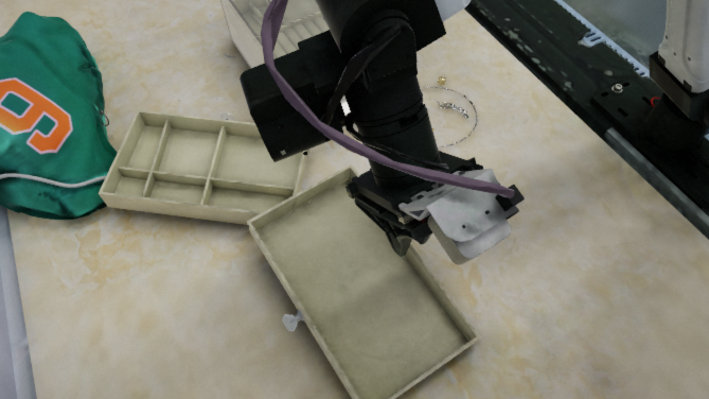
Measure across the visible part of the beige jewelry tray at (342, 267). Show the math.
Real size ≈ 23.2 cm
Edges: (284, 200), (419, 380)
Size in the image = √((419 - 284)² + (380 - 200)²) = 225 px
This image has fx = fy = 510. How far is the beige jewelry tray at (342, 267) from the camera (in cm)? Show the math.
Depth = focal length · real size / size in the image = 510 · 23.2 / 225 = 52.6 cm
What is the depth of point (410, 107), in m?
0.381
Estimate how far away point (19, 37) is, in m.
0.622
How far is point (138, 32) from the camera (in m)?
0.817
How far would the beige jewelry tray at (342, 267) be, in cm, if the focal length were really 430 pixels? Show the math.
Depth = focal length · real size / size in the image = 430 · 23.2 / 225 = 44.3 cm
